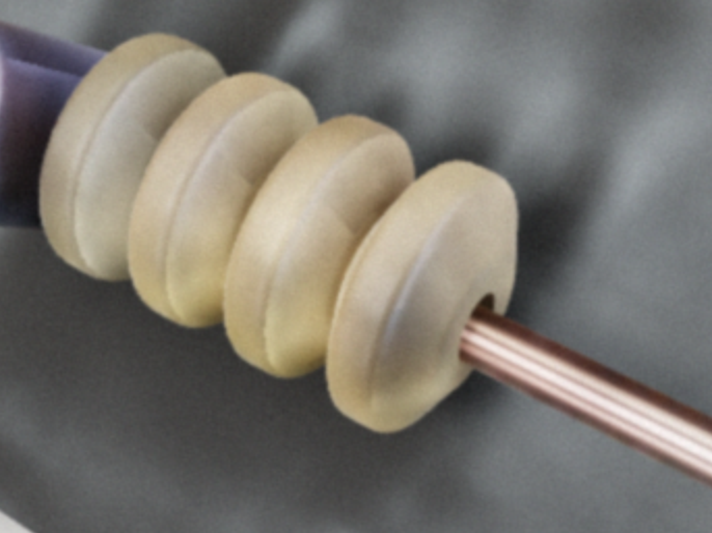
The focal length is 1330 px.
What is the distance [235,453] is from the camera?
0.18m

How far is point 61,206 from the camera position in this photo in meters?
0.15

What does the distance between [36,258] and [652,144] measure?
3.47 inches

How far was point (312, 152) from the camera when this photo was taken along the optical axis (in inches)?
5.43

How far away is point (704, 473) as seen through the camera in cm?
13.1

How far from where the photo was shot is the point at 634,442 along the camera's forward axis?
0.439 feet

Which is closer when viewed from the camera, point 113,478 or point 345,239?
point 345,239

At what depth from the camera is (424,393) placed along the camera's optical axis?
139 mm

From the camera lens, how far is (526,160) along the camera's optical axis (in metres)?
0.16

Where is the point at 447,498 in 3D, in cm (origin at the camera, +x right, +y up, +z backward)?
(1.1, -2.8, -16.4)

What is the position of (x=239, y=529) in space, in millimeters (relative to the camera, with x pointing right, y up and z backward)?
(-15, -35, -176)

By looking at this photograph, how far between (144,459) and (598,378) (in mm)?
72

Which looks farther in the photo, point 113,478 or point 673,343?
point 113,478

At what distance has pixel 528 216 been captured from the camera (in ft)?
0.53

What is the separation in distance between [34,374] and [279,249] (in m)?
0.07

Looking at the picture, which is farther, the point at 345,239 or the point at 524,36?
the point at 524,36

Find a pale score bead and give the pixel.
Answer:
(405,287)

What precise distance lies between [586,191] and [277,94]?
0.126 feet
